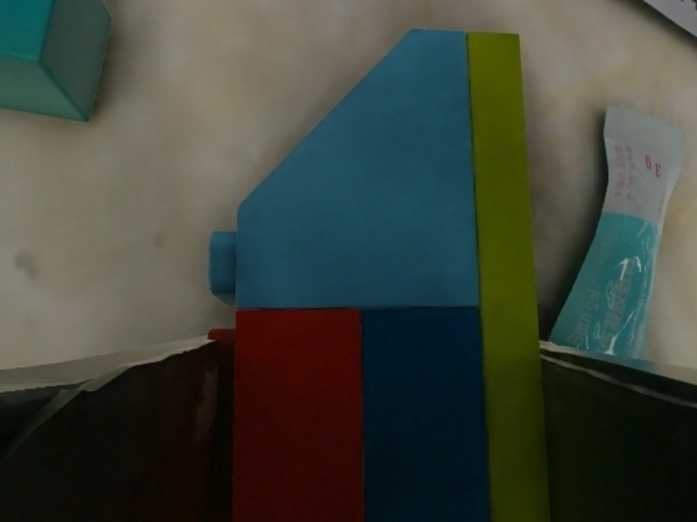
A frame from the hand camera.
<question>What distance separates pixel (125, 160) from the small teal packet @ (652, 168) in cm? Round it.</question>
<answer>12 centimeters</answer>
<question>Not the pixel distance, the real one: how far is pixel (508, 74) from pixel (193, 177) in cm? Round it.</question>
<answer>7 centimeters</answer>
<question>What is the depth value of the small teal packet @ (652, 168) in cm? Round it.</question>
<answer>12 centimeters</answer>
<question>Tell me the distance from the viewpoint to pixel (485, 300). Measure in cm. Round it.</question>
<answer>9 centimeters</answer>
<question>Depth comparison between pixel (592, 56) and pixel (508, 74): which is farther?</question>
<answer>pixel (592, 56)</answer>
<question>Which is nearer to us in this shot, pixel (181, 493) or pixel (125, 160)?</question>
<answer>pixel (181, 493)</answer>
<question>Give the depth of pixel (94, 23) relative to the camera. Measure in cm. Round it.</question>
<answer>11 centimeters</answer>
